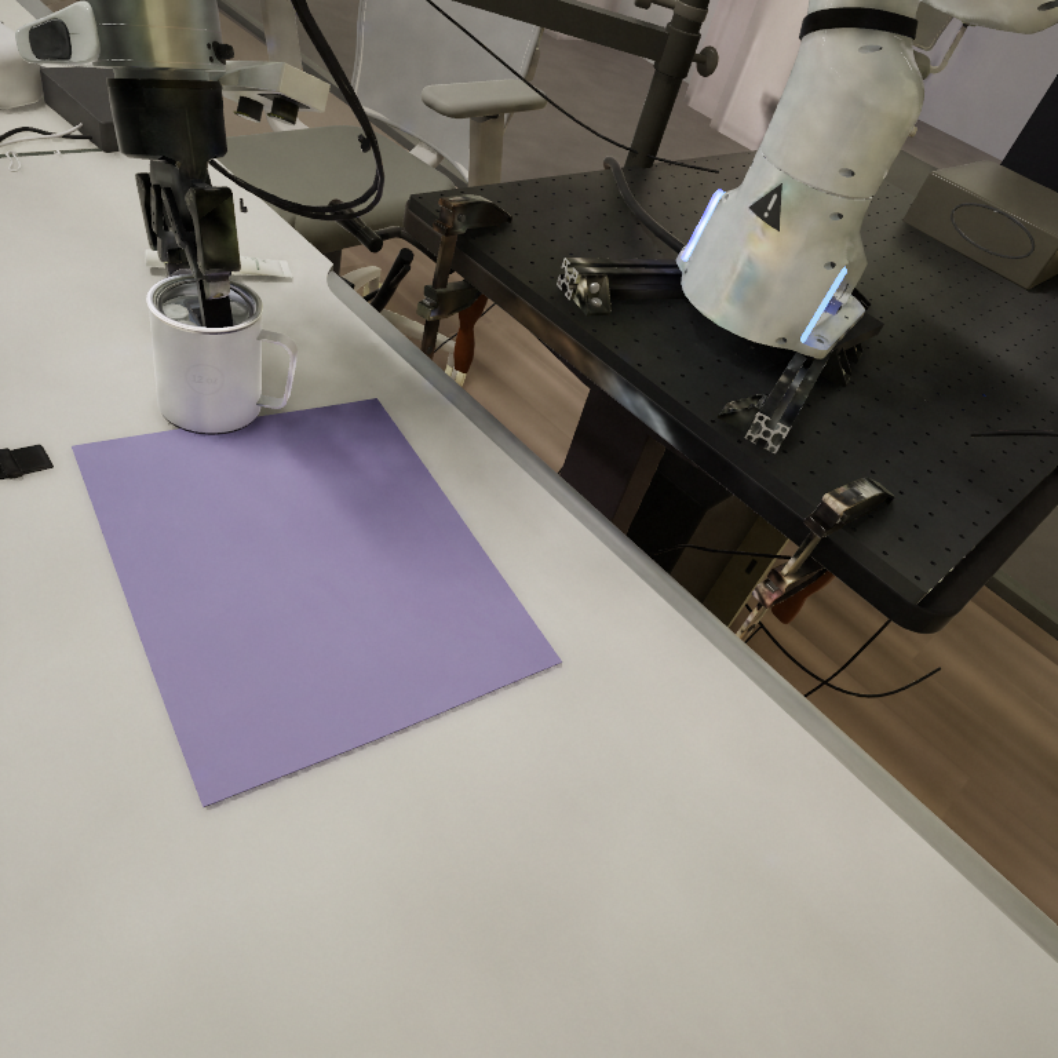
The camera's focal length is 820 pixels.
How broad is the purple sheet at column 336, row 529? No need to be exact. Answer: About 0.26 meters
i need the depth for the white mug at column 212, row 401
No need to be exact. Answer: About 0.66 meters
